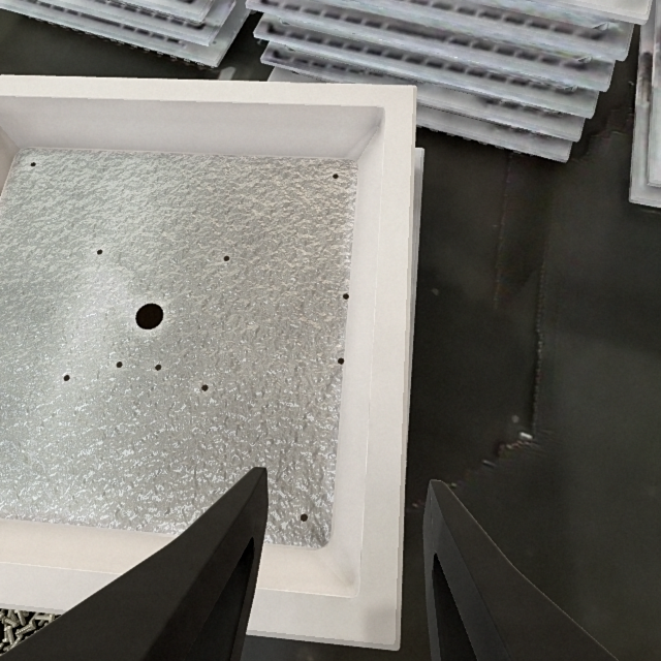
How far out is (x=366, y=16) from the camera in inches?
10.48

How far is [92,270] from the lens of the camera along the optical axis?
0.658ft

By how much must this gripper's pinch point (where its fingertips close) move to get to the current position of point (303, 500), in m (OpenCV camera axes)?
(-0.013, 0.021, 0.057)

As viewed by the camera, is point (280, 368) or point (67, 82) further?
point (67, 82)

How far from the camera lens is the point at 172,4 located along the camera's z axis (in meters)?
0.30

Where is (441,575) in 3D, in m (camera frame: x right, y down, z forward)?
(0.022, 0.048, 0.096)

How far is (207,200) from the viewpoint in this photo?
0.21m

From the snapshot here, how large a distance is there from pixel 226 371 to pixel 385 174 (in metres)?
0.10

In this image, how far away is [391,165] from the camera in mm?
186

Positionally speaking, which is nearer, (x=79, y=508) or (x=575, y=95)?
(x=79, y=508)

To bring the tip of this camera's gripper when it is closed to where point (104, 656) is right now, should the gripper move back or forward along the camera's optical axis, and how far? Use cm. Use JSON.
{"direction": "back", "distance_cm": 5.9}

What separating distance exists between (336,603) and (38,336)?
0.15m

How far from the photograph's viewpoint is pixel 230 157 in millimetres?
216

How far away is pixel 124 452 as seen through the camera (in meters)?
0.17

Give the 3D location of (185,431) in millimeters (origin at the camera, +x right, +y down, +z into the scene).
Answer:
(-53, 37, 177)

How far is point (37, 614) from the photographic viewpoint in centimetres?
25.0

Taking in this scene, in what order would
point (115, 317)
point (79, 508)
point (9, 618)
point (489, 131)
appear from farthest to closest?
point (489, 131) > point (9, 618) > point (115, 317) > point (79, 508)

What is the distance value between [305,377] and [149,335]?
0.06 m

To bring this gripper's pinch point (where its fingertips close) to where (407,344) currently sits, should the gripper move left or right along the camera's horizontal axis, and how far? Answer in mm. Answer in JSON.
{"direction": "right", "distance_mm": 22}

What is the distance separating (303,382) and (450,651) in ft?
0.35

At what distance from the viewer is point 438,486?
0.10 meters

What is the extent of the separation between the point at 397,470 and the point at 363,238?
0.301 feet

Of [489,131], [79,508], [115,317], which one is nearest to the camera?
[79,508]

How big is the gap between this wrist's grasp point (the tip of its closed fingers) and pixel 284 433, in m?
0.07

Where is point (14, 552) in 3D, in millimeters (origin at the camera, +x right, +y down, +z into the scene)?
(-101, 71, 156)

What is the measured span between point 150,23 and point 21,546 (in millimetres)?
321

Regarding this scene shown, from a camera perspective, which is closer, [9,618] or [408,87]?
[408,87]
